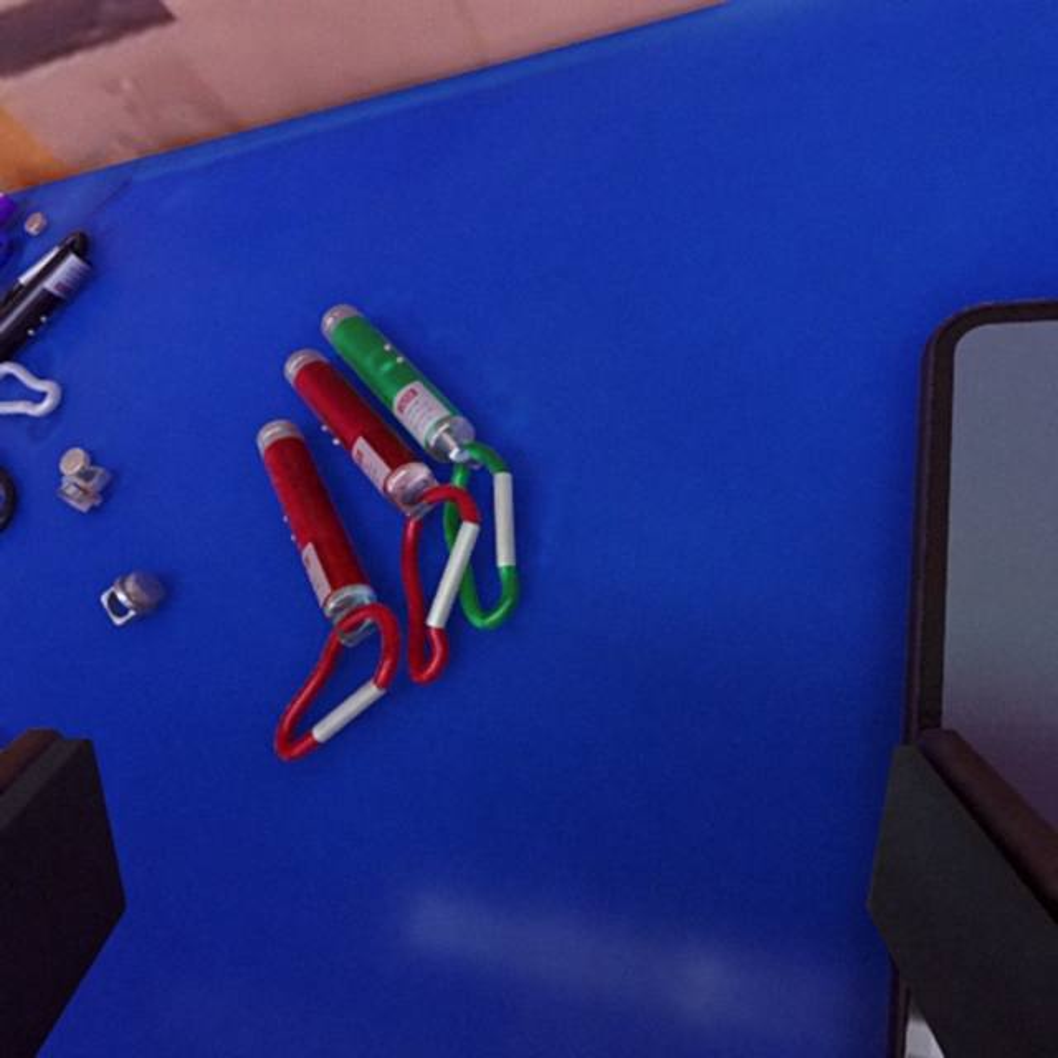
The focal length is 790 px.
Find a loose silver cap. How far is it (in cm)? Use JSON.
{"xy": [144, 587], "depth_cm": 21.9}
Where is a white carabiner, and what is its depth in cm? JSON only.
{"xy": [38, 386], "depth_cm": 28.6}
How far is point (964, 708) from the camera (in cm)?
13.2
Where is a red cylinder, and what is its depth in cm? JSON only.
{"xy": [397, 462], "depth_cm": 19.4}
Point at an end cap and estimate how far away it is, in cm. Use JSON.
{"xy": [83, 491], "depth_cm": 24.6}
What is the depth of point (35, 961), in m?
0.07
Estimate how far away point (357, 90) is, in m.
0.28
